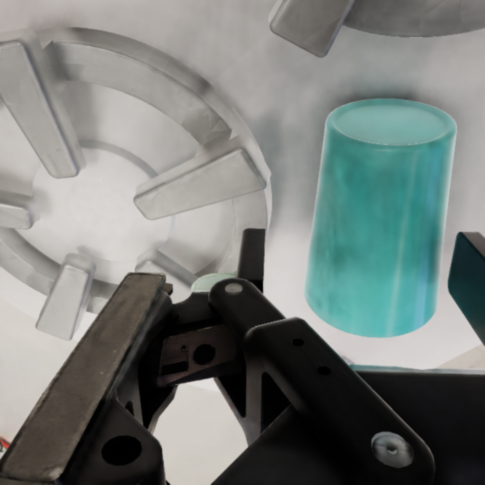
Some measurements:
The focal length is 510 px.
gripper line-up move for the surface at (136, 61) = Left 71 millimeters, up 59 millimeters.
gripper line-up move for the surface at (448, 251) = Right 44 millimeters, down 15 millimeters.
gripper line-up move for the surface at (209, 90) = Left 49 millimeters, up 49 millimeters.
fingertip approach distance the surface at (209, 90) = 18 millimeters.
fingertips to the surface at (136, 61) along approach axis = 9 millimeters.
forward reach from the gripper tips to the surface at (448, 251) = 32 millimeters.
